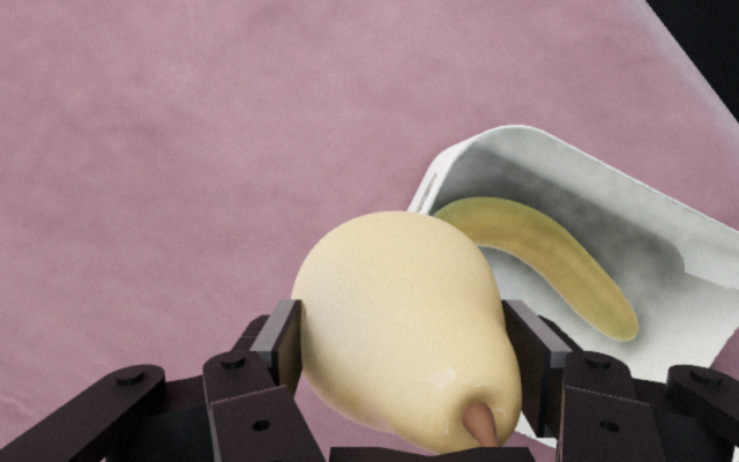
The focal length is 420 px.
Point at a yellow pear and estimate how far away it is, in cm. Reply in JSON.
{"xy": [393, 349], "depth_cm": 9.4}
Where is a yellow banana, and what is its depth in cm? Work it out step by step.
Location: (502, 216)
Edge pixels: (464, 198), (637, 317)
Apparent span = √((637 - 464)² + (317 - 198)²) = 210 px
Actual span ≈ 16.1 cm
Depth = focal length × actual span / apparent span = 420 × 16.1 / 210 = 32.2 cm
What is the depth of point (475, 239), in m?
0.303
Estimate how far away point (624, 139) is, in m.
0.326
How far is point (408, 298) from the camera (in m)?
0.104
